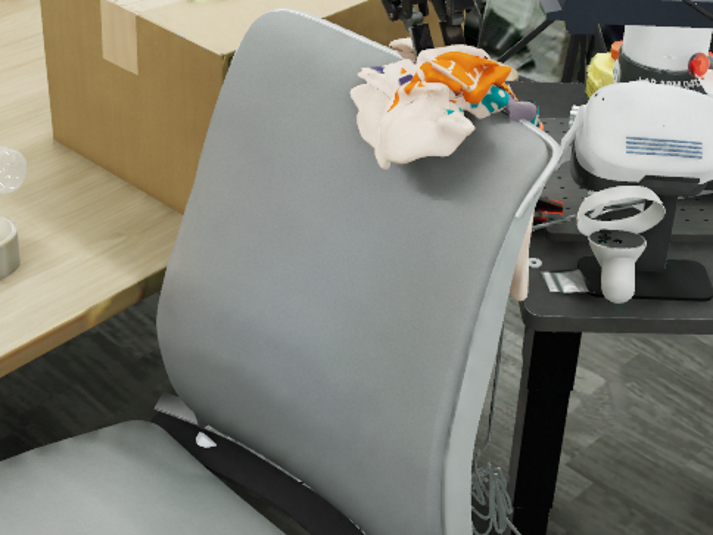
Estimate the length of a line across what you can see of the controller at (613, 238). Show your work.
Actual span ≈ 8.1 cm
Edge pixels: (576, 224), (643, 250)
Span in the image = sqrt((643 - 576)^2 + (250 - 224)^2) = 72 px
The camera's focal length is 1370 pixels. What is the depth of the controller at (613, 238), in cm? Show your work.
Distance = focal length * actual span / span in the image = 1370 * 8.1 / 72 = 154.1 cm
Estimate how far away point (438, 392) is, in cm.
132.1
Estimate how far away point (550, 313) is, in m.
1.560
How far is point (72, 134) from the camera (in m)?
1.880
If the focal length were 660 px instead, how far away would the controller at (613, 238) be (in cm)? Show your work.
Distance = focal length * actual span / span in the image = 660 * 8.1 / 72 = 74.2 cm
